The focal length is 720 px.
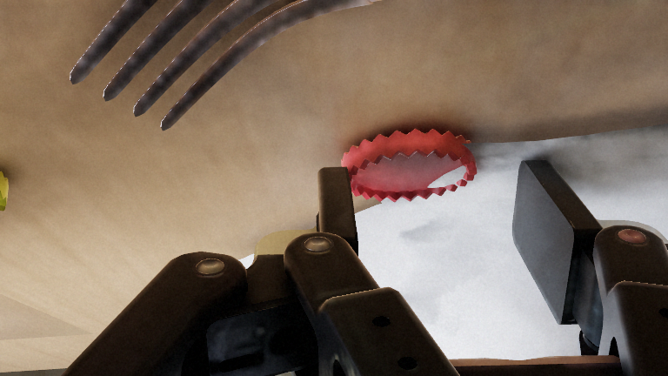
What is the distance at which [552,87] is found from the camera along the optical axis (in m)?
0.147

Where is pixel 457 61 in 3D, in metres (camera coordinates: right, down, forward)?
(0.023, -0.024, 0.135)

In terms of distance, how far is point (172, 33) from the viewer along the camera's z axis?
0.108 meters

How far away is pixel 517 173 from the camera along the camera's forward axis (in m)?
0.172

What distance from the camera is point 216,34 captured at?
11.2 cm

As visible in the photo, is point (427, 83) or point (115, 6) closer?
point (115, 6)

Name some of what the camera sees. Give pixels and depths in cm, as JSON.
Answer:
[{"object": "red disc", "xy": [418, 164], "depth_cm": 17.0}, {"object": "silver fork", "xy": [243, 43], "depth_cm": 11.6}]

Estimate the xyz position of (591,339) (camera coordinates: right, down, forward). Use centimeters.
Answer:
(4.8, 2.8, 13.3)

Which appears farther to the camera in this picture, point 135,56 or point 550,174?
point 550,174

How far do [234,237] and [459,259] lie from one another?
0.073m

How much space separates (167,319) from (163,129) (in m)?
0.033

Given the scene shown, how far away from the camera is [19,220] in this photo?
0.676 ft

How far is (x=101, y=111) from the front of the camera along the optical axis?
146mm

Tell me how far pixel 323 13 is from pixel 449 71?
1.35 inches

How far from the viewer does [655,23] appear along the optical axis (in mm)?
127

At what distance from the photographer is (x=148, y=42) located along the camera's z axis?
107 mm

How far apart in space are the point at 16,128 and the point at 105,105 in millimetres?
22

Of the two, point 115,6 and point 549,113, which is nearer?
point 115,6
